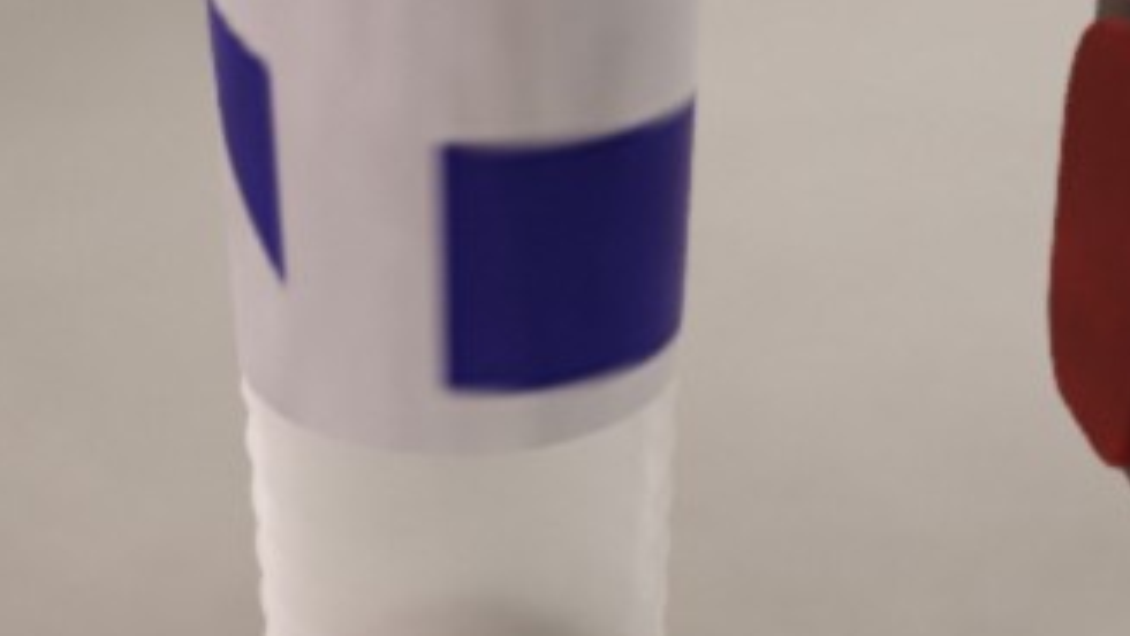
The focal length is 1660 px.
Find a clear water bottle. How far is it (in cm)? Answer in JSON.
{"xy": [495, 108], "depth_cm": 18.2}
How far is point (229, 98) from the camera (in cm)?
19.9
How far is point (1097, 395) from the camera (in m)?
0.124
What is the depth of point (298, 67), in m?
0.185
